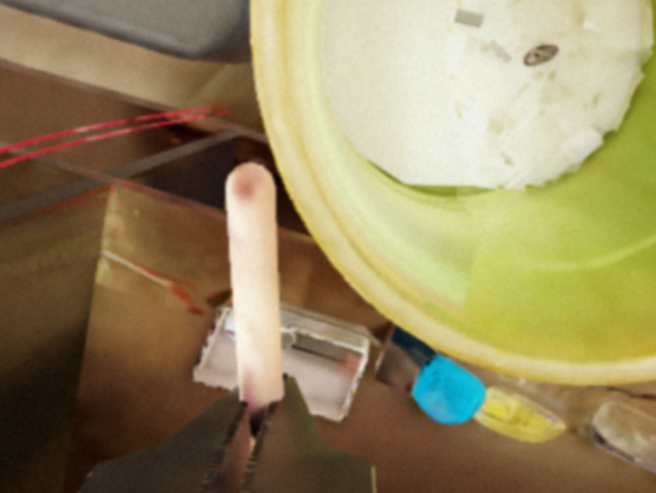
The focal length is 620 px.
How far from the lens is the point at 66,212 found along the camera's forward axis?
45.1 centimetres

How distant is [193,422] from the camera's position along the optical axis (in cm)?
7.6

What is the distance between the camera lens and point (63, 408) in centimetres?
54.1

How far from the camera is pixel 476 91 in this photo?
0.481 metres

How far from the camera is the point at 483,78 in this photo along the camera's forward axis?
1.569 ft

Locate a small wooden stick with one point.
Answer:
(254,374)

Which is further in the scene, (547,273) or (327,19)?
(327,19)

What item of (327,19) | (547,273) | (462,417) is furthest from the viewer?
(327,19)

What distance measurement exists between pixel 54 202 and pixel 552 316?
33.2 cm

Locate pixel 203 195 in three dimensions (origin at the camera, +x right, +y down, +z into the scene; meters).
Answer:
(-0.153, -0.062, 0.781)

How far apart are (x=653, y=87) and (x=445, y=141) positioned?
15.1 centimetres

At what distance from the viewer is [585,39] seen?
45.9 cm

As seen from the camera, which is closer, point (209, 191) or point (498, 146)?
point (498, 146)

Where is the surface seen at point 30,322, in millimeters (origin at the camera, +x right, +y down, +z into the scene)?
(-210, 54, 442)

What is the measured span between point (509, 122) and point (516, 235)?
10.1 centimetres

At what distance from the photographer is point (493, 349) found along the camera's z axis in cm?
26.1

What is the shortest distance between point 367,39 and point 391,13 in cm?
2.6

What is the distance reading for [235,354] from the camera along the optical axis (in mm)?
528
